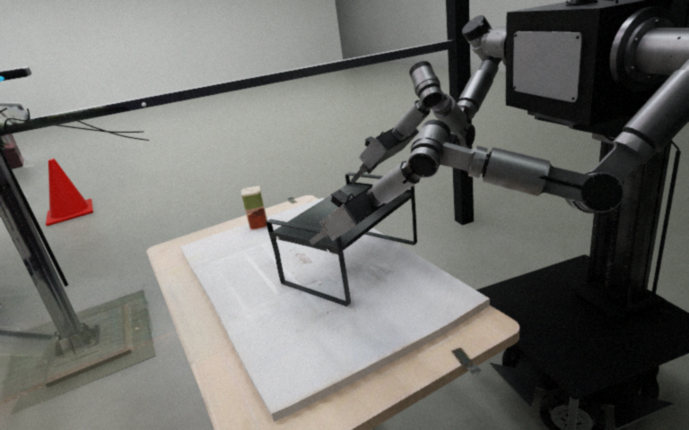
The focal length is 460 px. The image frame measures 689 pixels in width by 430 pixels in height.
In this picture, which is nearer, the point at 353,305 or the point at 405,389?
the point at 405,389

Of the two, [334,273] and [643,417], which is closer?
[334,273]

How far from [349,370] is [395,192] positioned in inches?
13.53

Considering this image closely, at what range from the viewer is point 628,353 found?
4.037ft

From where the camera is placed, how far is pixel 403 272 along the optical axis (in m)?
1.130

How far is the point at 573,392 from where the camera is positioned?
1.141 m

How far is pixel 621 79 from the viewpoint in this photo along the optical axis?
90.1 cm

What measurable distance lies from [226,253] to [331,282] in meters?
0.388

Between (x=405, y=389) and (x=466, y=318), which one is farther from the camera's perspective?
(x=466, y=318)

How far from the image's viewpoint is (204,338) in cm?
103.6

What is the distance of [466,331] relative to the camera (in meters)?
0.940

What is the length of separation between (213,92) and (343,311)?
1324mm

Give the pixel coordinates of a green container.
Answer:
[254,214]

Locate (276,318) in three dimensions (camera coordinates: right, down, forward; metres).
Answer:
(-0.152, 0.232, 1.033)

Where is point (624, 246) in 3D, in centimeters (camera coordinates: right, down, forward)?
(81.0, 9.2, 133.0)

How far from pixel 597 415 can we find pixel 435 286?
2.197 ft

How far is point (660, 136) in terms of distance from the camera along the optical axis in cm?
70.9

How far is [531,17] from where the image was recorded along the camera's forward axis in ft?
3.442
